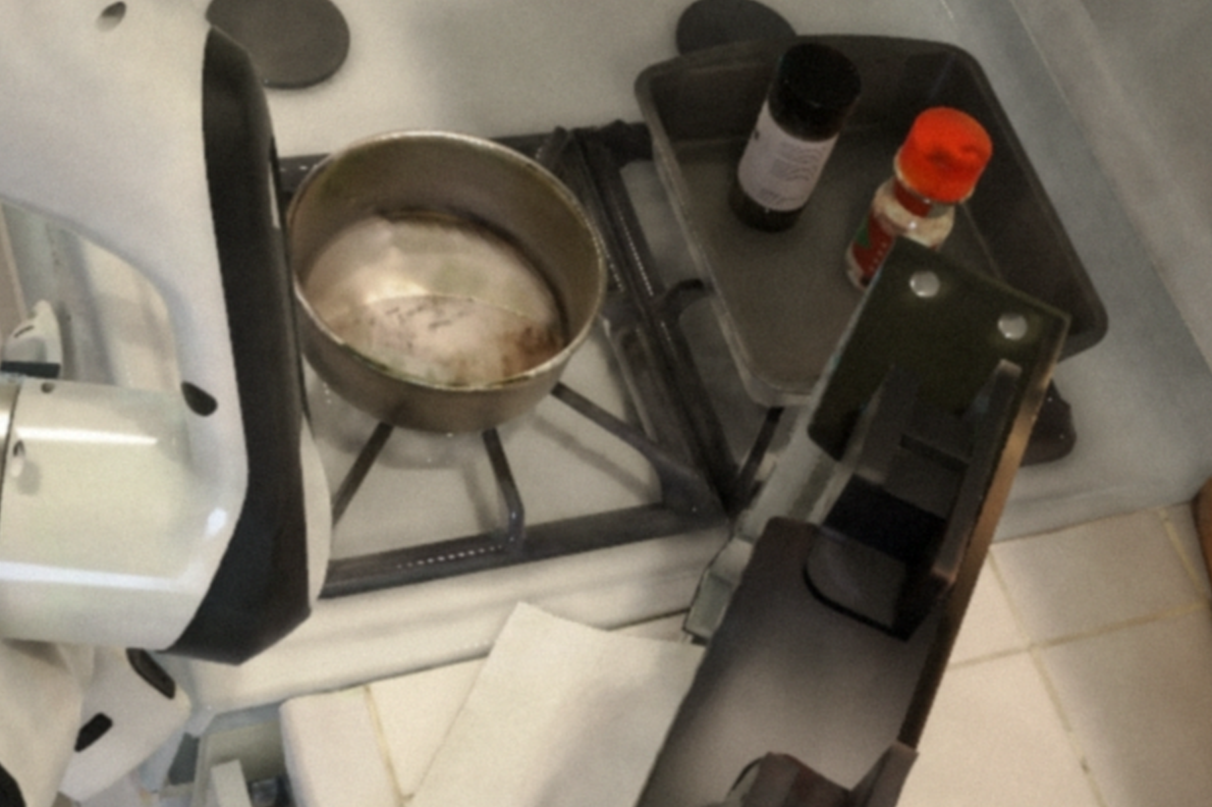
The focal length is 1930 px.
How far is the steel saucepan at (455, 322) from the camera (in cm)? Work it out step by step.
True size ≈ 16.1 cm
Edge pixels: (433, 129), (468, 433)
Apparent size = sqrt((468 - 433)^2 + (433 - 129)^2) = 306 px
Distance from the camera = focal length * true size / apparent size = 1930 * 16.1 / 306 = 101.5 cm
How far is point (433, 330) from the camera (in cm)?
98.4
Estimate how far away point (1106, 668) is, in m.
1.01
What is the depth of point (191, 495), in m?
0.67
